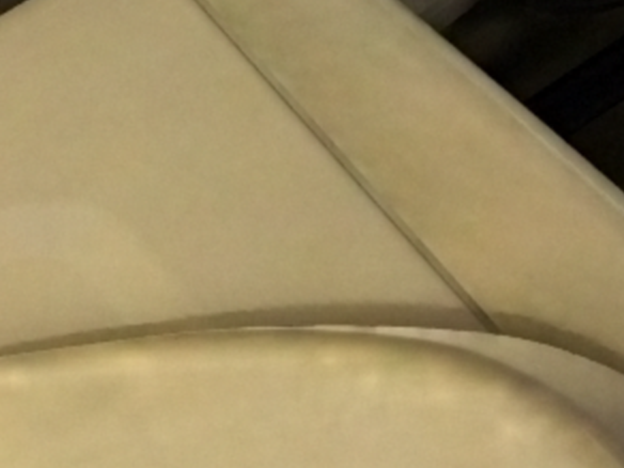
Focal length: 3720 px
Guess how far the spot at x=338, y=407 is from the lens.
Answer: Around 579 millimetres.
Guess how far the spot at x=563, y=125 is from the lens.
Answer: Around 1646 millimetres.
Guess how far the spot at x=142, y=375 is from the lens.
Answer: Around 592 millimetres.
